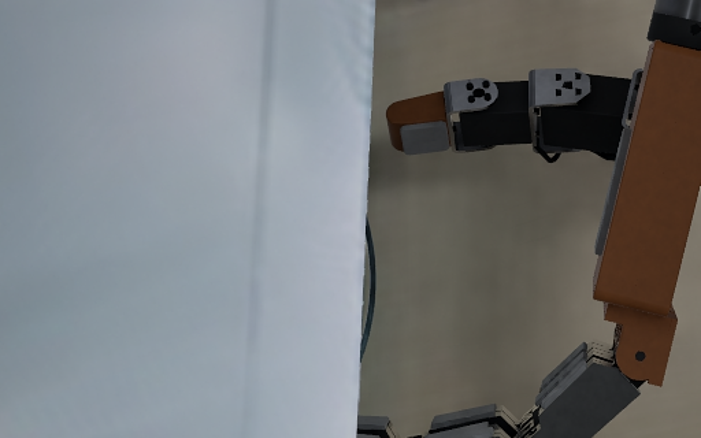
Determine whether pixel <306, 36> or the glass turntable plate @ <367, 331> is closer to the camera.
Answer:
pixel <306, 36>
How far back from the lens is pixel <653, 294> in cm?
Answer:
112.4
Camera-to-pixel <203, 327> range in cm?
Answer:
109.4
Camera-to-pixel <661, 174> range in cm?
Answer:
112.1
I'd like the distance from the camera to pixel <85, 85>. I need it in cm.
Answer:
111.7
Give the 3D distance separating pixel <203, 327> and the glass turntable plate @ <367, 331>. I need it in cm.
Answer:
21.3
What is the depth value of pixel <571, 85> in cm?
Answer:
125.5
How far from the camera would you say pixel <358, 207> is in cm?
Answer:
110.3
